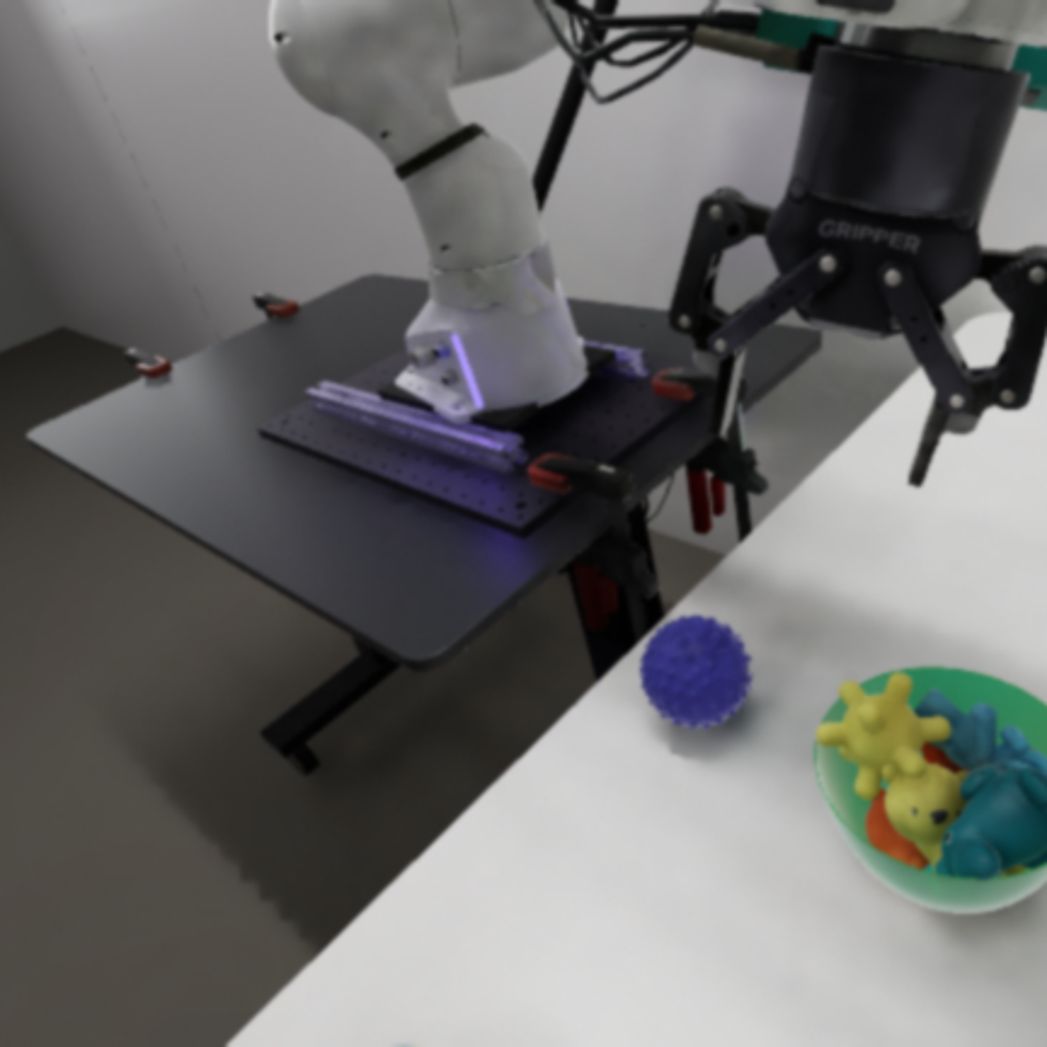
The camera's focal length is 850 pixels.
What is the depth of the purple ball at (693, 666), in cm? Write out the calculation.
True span ≈ 8.3 cm
Edges: (671, 622), (722, 724)
Span in pixels = sqrt((722 - 671)^2 + (724 - 622)^2) = 114 px
Depth = focal length * true span / span in pixels = 850 * 8.3 / 114 = 61.9 cm
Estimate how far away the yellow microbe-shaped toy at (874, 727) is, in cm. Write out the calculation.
True span ≈ 7.5 cm
Edges: (838, 686), (919, 777)
Span in pixels = sqrt((919 - 838)^2 + (777 - 686)^2) = 122 px
Depth = focal length * true span / span in pixels = 850 * 7.5 / 122 = 52.3 cm
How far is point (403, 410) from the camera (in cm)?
90.4
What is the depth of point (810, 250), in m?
0.341
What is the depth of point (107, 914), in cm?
135.8
